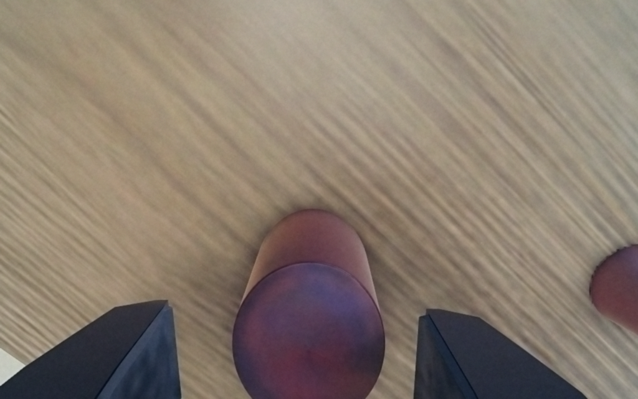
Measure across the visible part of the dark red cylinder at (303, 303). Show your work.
Physical span ≈ 2.9 cm
Opposite edges: (241, 303), (378, 303)
Span in pixels = 378 - 241 = 137 px
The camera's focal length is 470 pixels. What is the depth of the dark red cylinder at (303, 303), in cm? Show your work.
Distance = focal length × physical span / span in pixels = 470 × 2.9 / 137 = 9.9 cm
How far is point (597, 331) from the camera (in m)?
0.14
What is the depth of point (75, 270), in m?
0.14
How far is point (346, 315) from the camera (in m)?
0.10
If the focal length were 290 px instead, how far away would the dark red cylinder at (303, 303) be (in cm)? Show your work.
Distance = focal length × physical span / span in pixels = 290 × 2.9 / 137 = 6.1 cm
